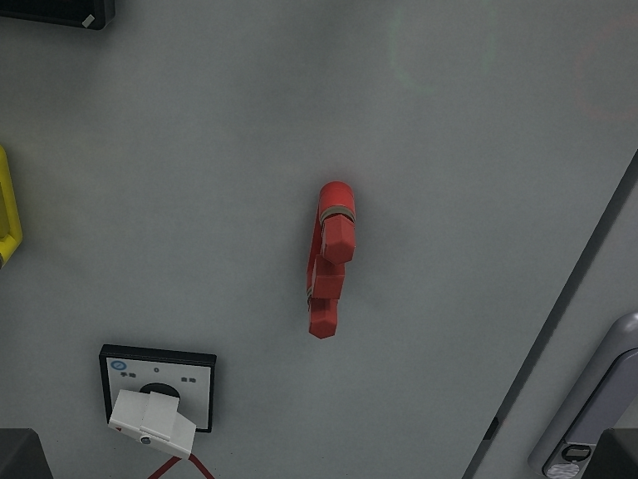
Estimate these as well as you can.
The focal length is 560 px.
Q: Depth of the surface at (197, 394) from the viewer?
A: 26.0 centimeters
Q: Depth of the surface at (410, 255) from the viewer?
A: 22.0 centimeters
Q: Depth of the surface at (184, 430) from the viewer?
A: 24.9 centimeters
Q: Depth of the surface at (236, 373) from the viewer?
A: 26.1 centimeters
Q: Depth of the surface at (202, 392) from the viewer?
A: 26.0 centimeters
Q: Depth of the surface at (495, 35) from the viewer?
A: 17.0 centimeters
Q: the camera and the surface at (462, 348) less than 20 centimeters apart? Yes or no?
A: no
